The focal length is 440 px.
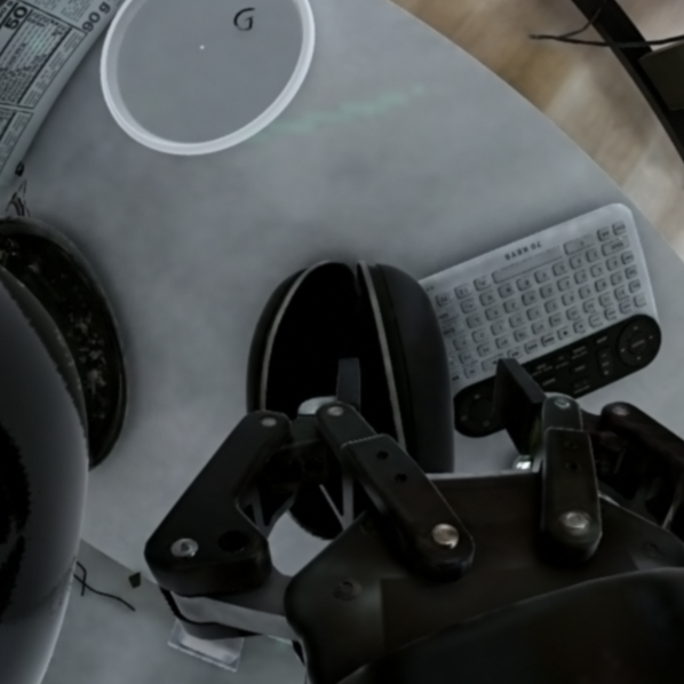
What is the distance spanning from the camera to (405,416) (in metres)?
0.170

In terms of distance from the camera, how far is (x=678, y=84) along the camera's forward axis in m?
0.509

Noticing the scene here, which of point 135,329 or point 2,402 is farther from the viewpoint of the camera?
point 135,329

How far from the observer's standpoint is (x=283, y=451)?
0.378ft

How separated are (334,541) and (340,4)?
9.21 inches

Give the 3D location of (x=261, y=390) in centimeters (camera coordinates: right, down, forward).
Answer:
(-3.4, 2.0, 18.4)

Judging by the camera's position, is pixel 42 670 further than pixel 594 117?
No

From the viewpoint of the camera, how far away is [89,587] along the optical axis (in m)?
0.344

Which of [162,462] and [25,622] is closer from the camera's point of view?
[25,622]

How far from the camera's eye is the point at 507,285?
0.667ft

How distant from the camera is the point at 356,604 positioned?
0.213 feet

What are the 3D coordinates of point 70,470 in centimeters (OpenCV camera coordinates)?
(-11.6, 5.4, 15.8)

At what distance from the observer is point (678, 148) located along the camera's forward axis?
622 mm

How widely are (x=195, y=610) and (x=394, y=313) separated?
0.130 meters

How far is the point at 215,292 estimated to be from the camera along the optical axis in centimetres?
23.7

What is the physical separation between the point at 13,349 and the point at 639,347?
0.970ft

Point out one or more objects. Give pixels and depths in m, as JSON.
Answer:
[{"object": "round tub lid", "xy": [244, 33], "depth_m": 0.186}]

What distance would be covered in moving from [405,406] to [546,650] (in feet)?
0.452
